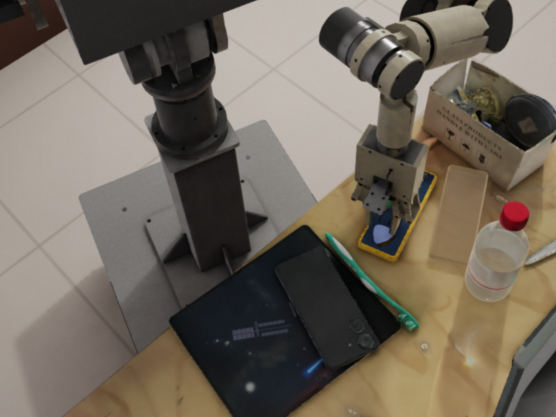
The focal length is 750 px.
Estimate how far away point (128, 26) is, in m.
0.990
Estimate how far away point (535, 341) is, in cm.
59.8
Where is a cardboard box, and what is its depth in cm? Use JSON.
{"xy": [472, 149], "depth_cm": 116.3}
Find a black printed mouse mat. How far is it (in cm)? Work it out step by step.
Location: (220, 326)
Edge pixels: (238, 269), (327, 385)
Apparent span = sqrt((327 - 238)^2 + (385 - 269)^2) = 146 px
Actual span ≈ 21.1 cm
Depth = focal length * actual span / apparent span = 750 * 21.1 / 146 = 108.4 cm
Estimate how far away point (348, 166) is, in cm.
211.9
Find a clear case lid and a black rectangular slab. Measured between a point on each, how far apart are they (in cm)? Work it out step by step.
Clear case lid: pixel (458, 247), depth ≈ 109.9 cm
Black rectangular slab: pixel (331, 332), depth ≈ 102.8 cm
Gap in the image plane ≈ 22.3 cm
Depth gap = 109.9 - 102.8 = 7.1 cm
Total distance = sqrt(gap in the image plane^2 + depth gap^2) = sqrt(22.3^2 + 7.1^2) = 23.4 cm
